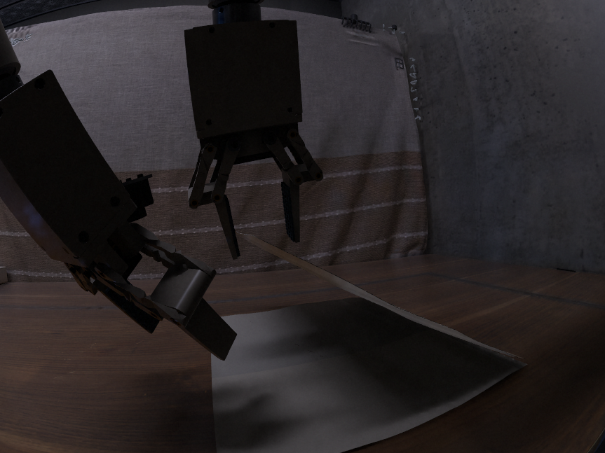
farther from camera: the surface at (371, 6) than the thin rectangular slab located at (406, 376)? Return a boolean.
True
Which of these is closer to the viewer: the surface at (73, 176) or the surface at (316, 178)? Tell me briefly.
Closer: the surface at (73, 176)
Give me the depth of the surface at (237, 220). Tell me briefly.
Roughly 30.0 in from the viewpoint.
the surface at (440, 383) vs the surface at (119, 449), which is further away
Answer in a sentence.
The surface at (440, 383) is farther.
From where this photo was taken, how far away is the surface at (567, 238)? Answer in a sentence.
That's 17.9 in.
Could you tell me how far apart the surface at (567, 238) and the thin rectangular slab located at (406, 376) really are? Tell me briefly.
approx 21.7 in
